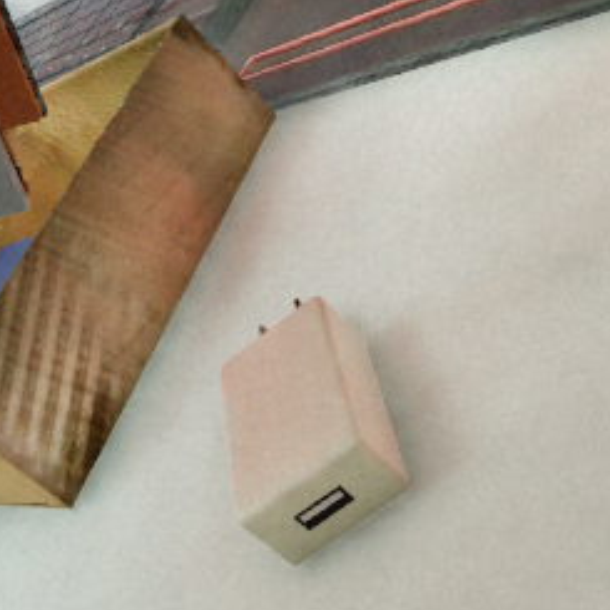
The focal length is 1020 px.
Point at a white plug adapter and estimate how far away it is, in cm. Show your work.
Position in the image: (287, 449)
Edges: (229, 453), (382, 404)
Apparent span = √((382 - 229)² + (453 - 404)²) = 161 px
Physical span ≈ 3.7 cm
Distance = focal length × physical span / apparent span = 1020 × 3.7 / 161 = 23.4 cm
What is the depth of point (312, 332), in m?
0.25
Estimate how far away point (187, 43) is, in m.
0.38
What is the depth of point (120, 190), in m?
0.35
